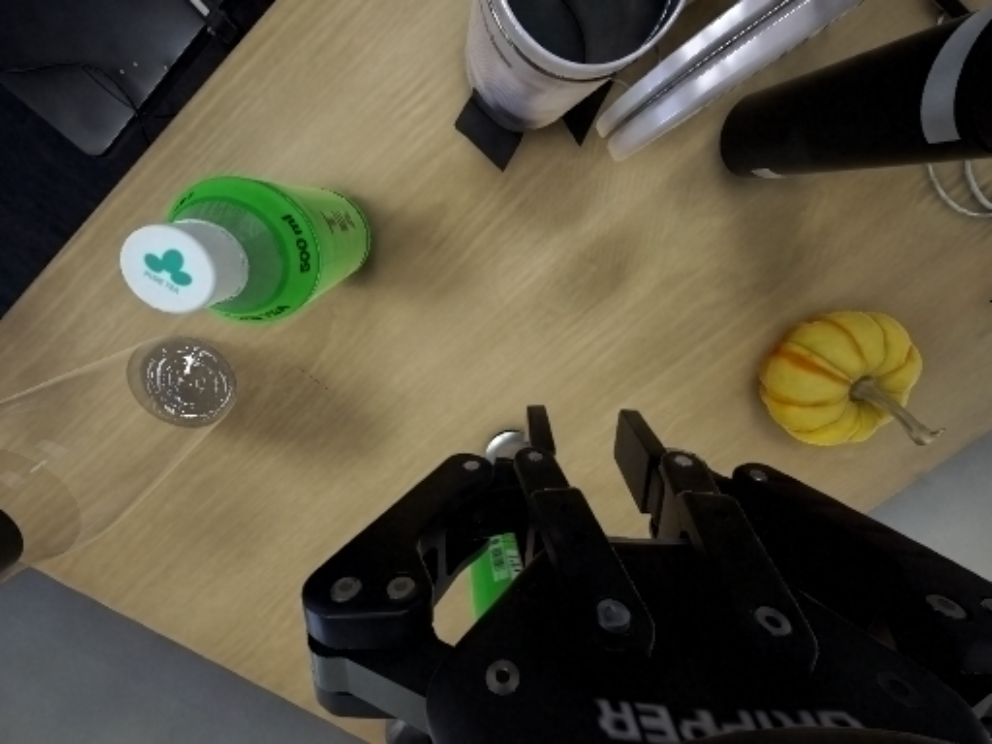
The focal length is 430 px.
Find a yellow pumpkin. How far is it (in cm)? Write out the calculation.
Pixel: (820, 365)
Opposite edges: (852, 312), (852, 441)
Size in the image = 441 - 312 = 129 px
Real size ~ 11.9 cm
Distance from the camera = focal length * real size / size in the image = 430 * 11.9 / 129 = 39.7 cm
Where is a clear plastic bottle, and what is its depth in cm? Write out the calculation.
Pixel: (142, 392)
Opposite edges: (71, 372), (131, 511)
Size in the image = sqrt((131 - 71)**2 + (511 - 372)**2) = 151 px
Real size ~ 9.1 cm
Distance from the camera = focal length * real size / size in the image = 430 * 9.1 / 151 = 25.9 cm
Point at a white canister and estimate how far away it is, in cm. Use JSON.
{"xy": [549, 41], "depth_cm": 30.5}
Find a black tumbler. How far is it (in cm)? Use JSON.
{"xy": [861, 95], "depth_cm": 22.7}
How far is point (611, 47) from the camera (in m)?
0.264
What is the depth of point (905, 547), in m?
0.091
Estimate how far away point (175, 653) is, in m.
0.496
